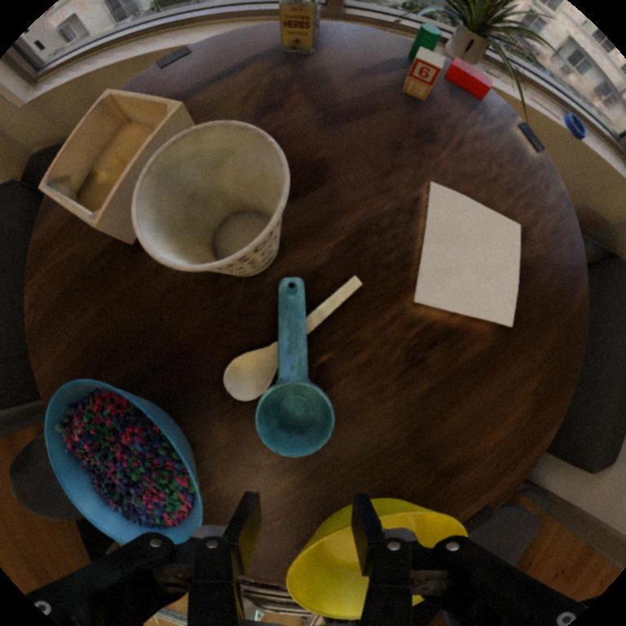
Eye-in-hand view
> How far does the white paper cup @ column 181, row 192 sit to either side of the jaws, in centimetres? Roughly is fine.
8 centimetres to the left
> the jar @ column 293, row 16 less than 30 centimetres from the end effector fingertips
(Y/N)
N
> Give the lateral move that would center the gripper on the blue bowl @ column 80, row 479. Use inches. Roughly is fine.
9 inches to the left
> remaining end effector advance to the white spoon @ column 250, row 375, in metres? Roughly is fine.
0.12 metres
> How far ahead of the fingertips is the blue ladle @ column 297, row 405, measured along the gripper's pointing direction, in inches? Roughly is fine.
5 inches
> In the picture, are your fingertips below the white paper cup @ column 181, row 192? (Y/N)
Y
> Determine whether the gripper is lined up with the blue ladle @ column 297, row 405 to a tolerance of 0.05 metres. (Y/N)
Y
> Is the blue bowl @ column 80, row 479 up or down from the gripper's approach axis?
down
